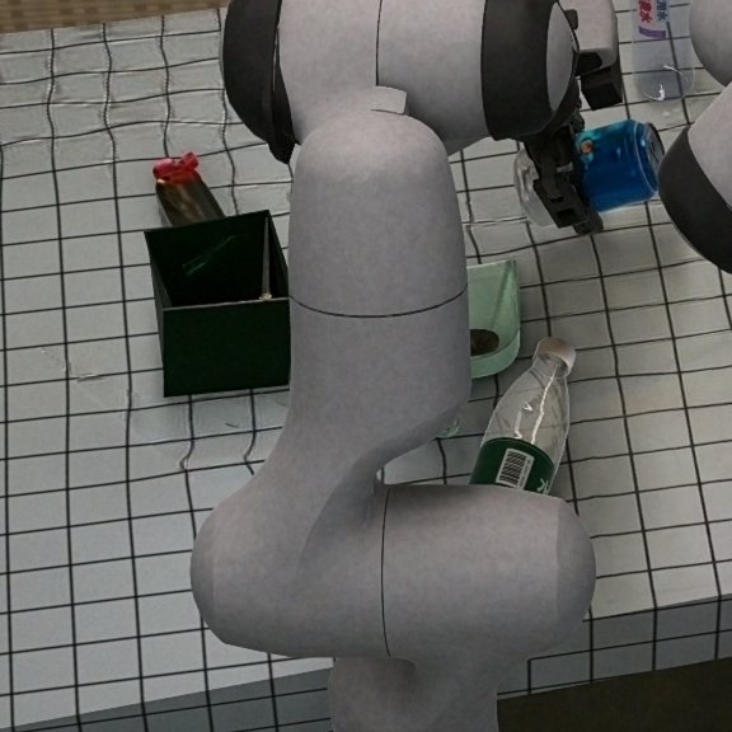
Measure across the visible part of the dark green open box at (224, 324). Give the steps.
True span ≈ 13.7 cm
Edge pixels: (212, 220), (233, 391)
Span in the image = √((233 − 212)² + (391 − 220)²) = 172 px
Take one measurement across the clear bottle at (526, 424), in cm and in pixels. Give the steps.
True span ≈ 5.9 cm
Edge pixels: (493, 413), (565, 438)
Span in the image = √((565 − 493)² + (438 − 413)²) = 76 px
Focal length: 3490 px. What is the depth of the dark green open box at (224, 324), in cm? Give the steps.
Depth = focal length × true span ÷ span in the image = 3490 × 13.7 ÷ 172 = 278.0 cm
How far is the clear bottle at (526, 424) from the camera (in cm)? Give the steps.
Depth = focal length × true span ÷ span in the image = 3490 × 5.9 ÷ 76 = 270.9 cm
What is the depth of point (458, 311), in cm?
212.6
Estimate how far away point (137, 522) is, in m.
2.704
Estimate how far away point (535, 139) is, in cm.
270.2
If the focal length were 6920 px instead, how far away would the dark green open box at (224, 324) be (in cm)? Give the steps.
Depth = focal length × true span ÷ span in the image = 6920 × 13.7 ÷ 172 = 551.2 cm
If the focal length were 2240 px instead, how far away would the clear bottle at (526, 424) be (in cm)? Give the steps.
Depth = focal length × true span ÷ span in the image = 2240 × 5.9 ÷ 76 = 173.9 cm
